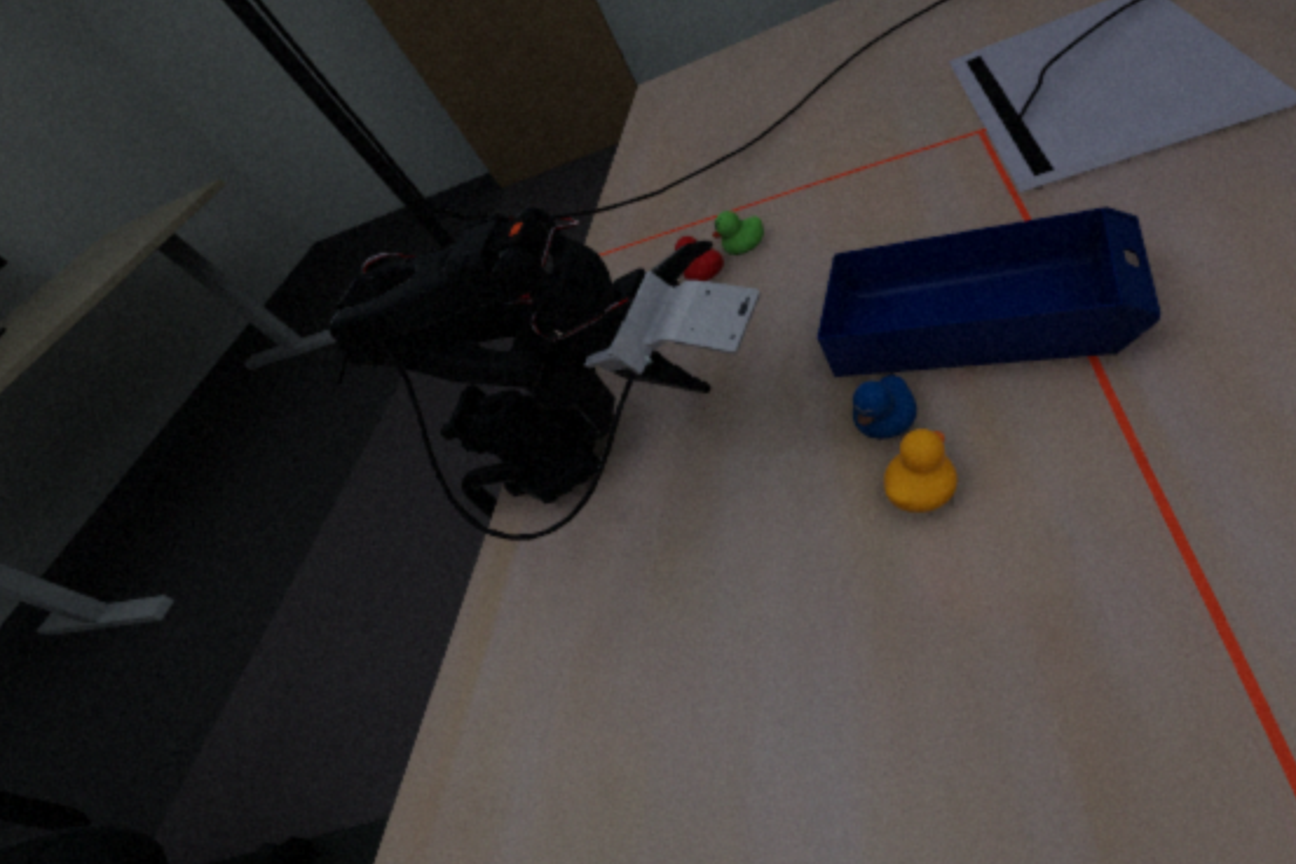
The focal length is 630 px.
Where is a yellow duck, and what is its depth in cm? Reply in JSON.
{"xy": [912, 488], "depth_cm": 39.1}
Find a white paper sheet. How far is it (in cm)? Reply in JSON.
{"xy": [1137, 92], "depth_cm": 57.5}
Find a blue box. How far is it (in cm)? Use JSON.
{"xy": [908, 312], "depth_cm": 51.3}
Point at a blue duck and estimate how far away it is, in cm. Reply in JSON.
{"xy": [872, 410], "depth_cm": 42.4}
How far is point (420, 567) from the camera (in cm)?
167.3
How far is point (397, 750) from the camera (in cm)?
133.9
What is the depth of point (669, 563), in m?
0.45
